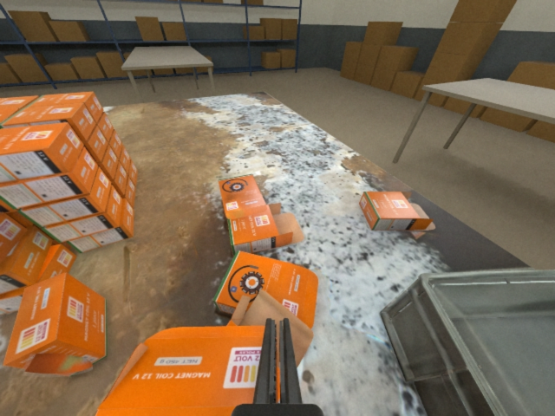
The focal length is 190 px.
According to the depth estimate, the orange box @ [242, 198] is 20 inches from the camera.
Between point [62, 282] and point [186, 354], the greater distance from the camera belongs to point [62, 282].
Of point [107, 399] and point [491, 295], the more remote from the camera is point [491, 295].
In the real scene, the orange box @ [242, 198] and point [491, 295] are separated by 19 inches, point to point.
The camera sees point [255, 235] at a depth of 17 inches.
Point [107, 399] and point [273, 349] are 4 inches apart.
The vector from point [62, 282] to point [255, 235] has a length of 12 inches.
